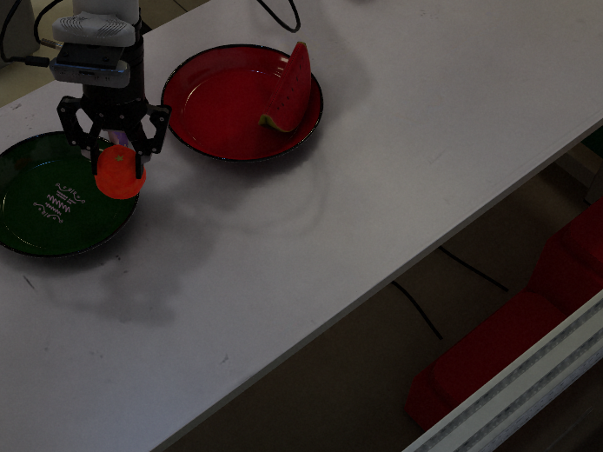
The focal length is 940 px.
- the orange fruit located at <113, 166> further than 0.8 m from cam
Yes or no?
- Yes.
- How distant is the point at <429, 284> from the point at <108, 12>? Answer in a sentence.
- The point at <429, 284> lies at a distance from the point at <108, 12> of about 1.07 m.
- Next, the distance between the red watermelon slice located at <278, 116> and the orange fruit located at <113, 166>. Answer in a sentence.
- A straight line from the red watermelon slice located at <278, 116> to the orange fruit located at <113, 166> would be 0.27 m long.
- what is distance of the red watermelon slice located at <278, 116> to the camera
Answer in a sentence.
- Looking through the camera, the red watermelon slice located at <278, 116> is about 1.36 m away.
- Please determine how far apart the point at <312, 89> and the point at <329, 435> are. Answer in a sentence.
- The straight-line distance between the point at <312, 89> and the point at <329, 435> is 0.65 m.
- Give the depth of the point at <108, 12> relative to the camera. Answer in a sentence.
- The camera depth at the point at <108, 12> is 1.04 m.
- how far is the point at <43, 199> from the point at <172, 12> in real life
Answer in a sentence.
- The estimated distance from the point at <43, 199> to the point at <172, 12> is 1.18 m.
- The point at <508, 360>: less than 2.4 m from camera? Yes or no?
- Yes.
